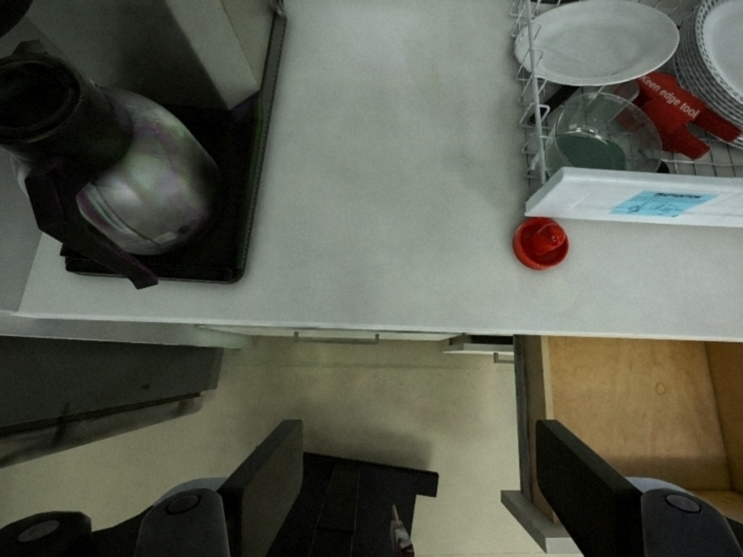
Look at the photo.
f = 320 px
fingertip-to-coffee carafe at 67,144 distance (cm): 36.6
the point at 122,210 left-right offset from the jaws (cm): left: 28.1
gripper aim correction toward the point at 20,61 (cm): left: 32.2; up: 23.9
L/R of the point at 285,254 w.r.t. gripper: left
gripper approach distance the point at 122,210 (cm): 20.2
the point at 122,210 vert. offset from the gripper's centerline, wrist cam (cm): up: 12.8
the point at 20,61 along-axis offset from the jaw tips (cm): 15.0
